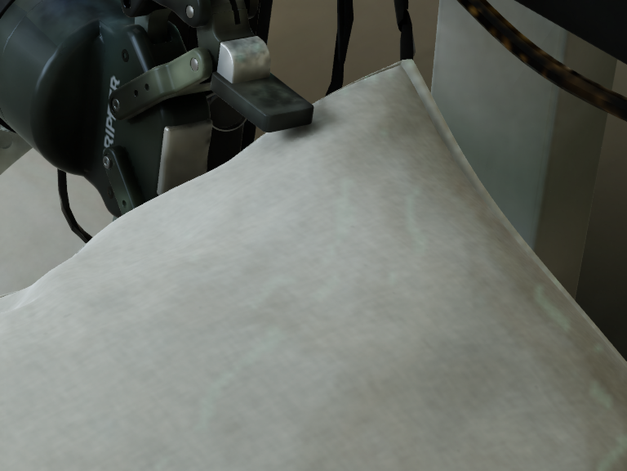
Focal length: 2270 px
> What depth does the camera see the point at (x=6, y=213) at?
118.8 centimetres
> Checking: how far is the point at (x=579, y=53) from my camera right now?
116.4 centimetres
> Depth reading at the point at (x=204, y=66)?
83.3 centimetres
> Range to the point at (x=411, y=233)?
76.8 centimetres
> How far does the point at (x=248, y=383) lie from the point of view of this shot?
69.9 centimetres
> Does the point at (x=497, y=219) fall at a range of less than 100 centimetres from the camera?
yes
> Need depth of the point at (x=623, y=123) from the camera.
187.9 centimetres
